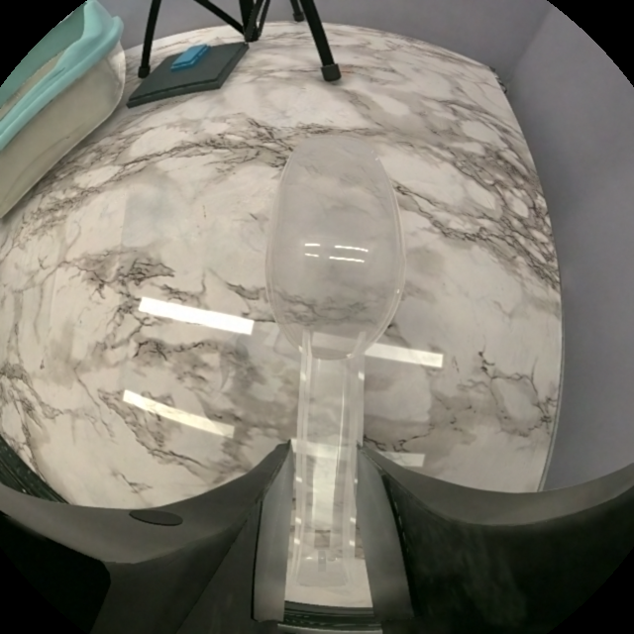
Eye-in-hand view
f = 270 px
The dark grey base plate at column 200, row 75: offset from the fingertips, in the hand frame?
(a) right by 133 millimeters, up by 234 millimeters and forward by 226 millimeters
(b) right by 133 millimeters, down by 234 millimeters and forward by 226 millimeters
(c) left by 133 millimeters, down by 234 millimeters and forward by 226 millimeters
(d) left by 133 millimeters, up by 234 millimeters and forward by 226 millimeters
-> (d) left by 133 millimeters, up by 234 millimeters and forward by 226 millimeters
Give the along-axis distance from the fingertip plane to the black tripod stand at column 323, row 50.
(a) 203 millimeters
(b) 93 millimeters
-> (a) 203 millimeters
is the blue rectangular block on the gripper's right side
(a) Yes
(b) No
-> (b) No
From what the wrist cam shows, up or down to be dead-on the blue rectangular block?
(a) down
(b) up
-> (b) up
